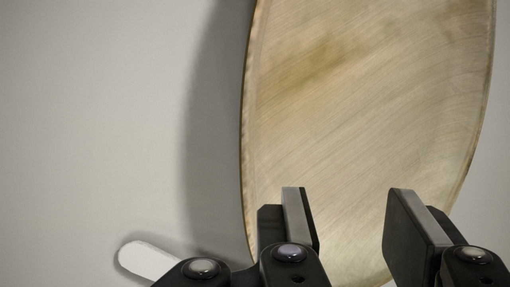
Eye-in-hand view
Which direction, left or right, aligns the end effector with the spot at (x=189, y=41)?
left

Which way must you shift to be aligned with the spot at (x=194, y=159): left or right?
left

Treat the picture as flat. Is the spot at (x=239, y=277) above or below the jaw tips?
below

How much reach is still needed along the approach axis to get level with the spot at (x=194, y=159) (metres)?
0.091

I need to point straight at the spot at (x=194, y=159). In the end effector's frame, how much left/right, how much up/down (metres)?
left by 0.051, down by 0.015

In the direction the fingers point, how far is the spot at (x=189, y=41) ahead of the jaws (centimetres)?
9.1

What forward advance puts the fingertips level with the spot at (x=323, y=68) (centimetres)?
14.7

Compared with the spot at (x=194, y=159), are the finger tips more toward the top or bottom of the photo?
bottom

